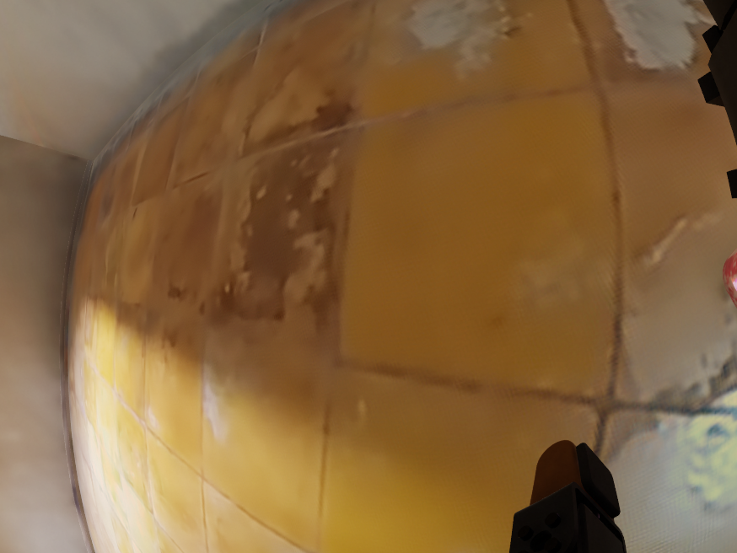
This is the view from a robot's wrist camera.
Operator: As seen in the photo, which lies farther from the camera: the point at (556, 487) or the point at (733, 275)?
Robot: The point at (733, 275)
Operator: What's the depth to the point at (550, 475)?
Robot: 0.086 meters
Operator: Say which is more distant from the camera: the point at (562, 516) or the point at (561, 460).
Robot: The point at (561, 460)
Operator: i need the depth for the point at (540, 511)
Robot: 0.069 meters
